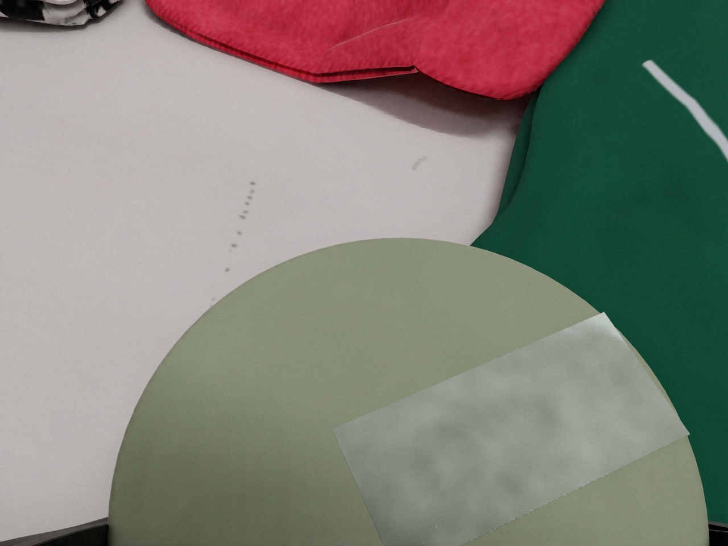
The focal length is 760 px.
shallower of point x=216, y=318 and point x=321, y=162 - point x=216, y=318
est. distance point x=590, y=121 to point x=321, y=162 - 3.4 inches
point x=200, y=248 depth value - 9.2 inches
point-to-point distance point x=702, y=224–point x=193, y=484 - 6.3 inches
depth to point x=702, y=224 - 8.1 inches
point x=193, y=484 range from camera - 3.8 inches
